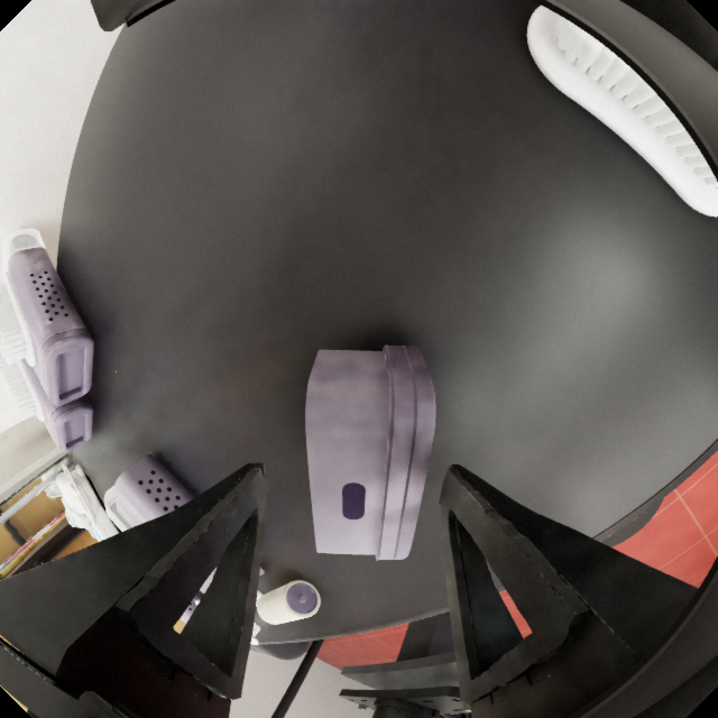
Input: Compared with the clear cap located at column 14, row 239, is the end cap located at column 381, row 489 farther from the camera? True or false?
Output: False
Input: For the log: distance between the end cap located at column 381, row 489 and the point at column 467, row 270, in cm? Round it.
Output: Straight line: 7 cm.
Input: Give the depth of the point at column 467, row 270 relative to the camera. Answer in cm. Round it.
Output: I'd say 10 cm.
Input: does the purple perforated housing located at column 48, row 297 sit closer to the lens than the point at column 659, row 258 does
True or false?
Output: False
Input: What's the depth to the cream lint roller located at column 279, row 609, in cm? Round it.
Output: Looks like 19 cm.
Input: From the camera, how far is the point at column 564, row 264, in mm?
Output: 87 mm from the camera.
